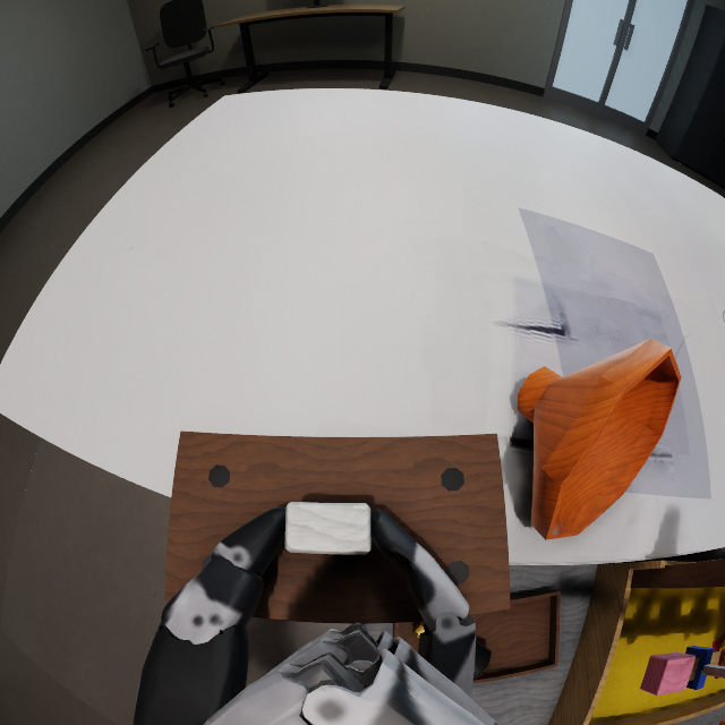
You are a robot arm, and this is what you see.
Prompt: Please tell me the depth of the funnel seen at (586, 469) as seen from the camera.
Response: Approximately 193 mm

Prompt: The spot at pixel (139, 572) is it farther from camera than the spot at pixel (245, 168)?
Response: Yes

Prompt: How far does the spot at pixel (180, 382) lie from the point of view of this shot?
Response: Approximately 234 mm

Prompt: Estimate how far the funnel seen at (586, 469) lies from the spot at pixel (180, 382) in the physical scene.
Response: Approximately 286 mm

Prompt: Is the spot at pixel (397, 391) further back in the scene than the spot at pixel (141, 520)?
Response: No

